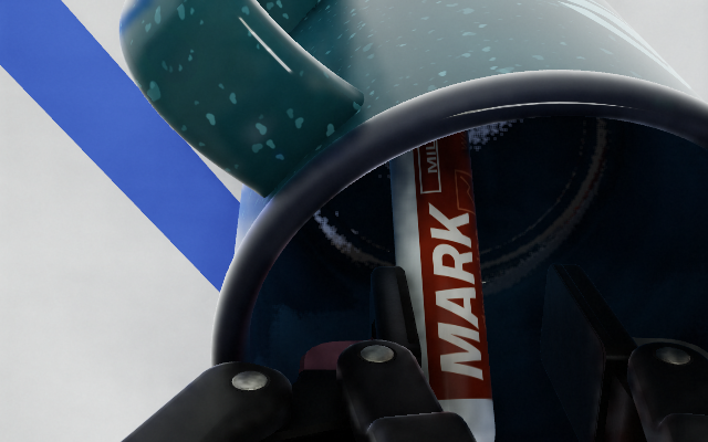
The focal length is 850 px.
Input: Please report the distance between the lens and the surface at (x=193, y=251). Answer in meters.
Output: around 0.232m
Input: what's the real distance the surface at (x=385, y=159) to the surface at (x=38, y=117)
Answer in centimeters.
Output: around 12.6cm
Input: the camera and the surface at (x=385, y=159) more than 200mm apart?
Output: no
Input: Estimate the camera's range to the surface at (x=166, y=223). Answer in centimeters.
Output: around 22.7cm
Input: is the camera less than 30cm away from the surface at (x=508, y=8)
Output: yes
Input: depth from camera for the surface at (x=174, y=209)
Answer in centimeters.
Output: around 22.4cm
